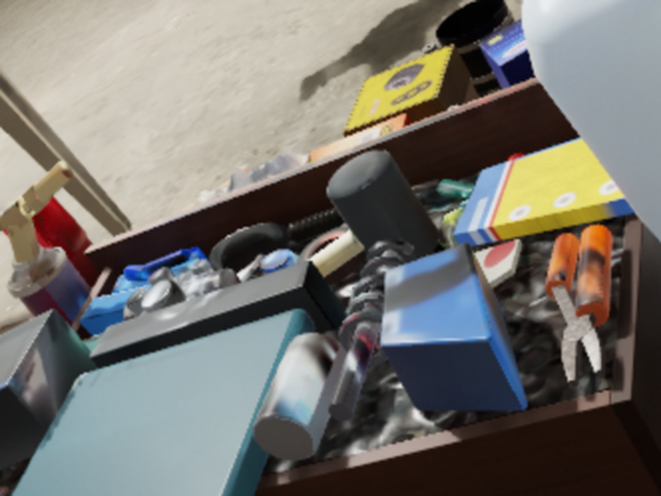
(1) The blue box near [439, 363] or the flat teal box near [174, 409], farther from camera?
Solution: the flat teal box
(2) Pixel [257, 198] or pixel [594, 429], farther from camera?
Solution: pixel [257, 198]
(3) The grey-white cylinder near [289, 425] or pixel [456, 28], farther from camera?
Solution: pixel [456, 28]
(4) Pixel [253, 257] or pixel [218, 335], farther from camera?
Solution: pixel [253, 257]
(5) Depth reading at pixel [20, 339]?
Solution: 115.6 cm
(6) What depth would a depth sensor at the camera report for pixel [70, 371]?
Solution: 116.5 cm
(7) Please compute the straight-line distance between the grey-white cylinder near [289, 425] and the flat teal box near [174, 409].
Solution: 15.1 cm
